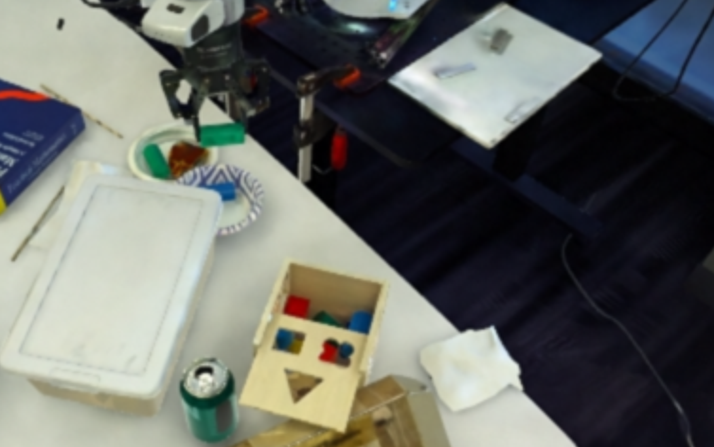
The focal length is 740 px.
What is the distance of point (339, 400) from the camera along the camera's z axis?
0.83m

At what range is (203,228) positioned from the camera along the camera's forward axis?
0.99 meters

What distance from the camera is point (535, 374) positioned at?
6.236ft

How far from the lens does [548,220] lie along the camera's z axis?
2.25m

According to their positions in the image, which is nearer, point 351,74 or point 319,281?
point 319,281

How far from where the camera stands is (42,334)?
2.815 ft

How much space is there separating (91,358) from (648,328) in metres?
1.60

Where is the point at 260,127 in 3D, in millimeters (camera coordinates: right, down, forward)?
(-322, -309, 2430)

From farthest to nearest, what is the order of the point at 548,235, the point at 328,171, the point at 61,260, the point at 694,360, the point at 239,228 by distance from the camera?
the point at 548,235 → the point at 694,360 → the point at 328,171 → the point at 239,228 → the point at 61,260

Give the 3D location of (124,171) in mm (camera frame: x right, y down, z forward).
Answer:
(-392, -87, 1216)

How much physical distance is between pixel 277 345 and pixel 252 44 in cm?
53.2

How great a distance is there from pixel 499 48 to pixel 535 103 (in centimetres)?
13.9

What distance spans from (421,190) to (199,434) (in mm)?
1501

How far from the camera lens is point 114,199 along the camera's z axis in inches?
39.78

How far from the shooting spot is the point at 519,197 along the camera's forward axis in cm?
221.1

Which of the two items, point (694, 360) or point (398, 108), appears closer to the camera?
point (398, 108)

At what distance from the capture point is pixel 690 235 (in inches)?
88.92

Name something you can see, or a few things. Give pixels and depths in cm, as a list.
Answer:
- container (108, 338): 86.3 cm
- wooden box (296, 393): 93.2 cm
- green soda can (197, 385): 84.0 cm
- white napkin (464, 364): 101.3 cm
